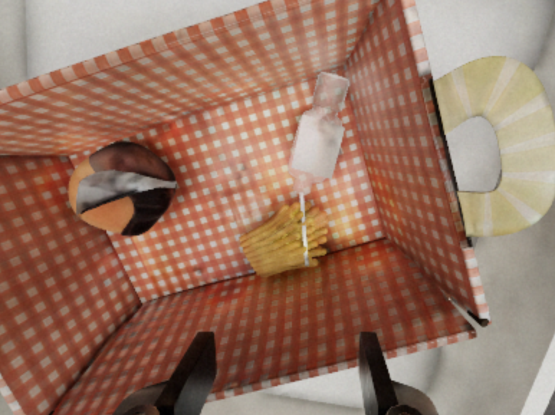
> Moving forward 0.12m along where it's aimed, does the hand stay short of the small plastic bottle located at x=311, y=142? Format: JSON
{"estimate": false}
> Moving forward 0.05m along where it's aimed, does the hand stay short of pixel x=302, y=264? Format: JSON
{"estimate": true}
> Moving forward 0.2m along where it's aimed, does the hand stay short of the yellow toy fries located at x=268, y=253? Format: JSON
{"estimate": false}
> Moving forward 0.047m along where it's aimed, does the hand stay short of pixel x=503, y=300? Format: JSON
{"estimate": true}
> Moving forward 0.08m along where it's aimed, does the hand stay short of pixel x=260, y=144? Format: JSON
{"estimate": true}
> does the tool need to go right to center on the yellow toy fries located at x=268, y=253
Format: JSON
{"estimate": false}
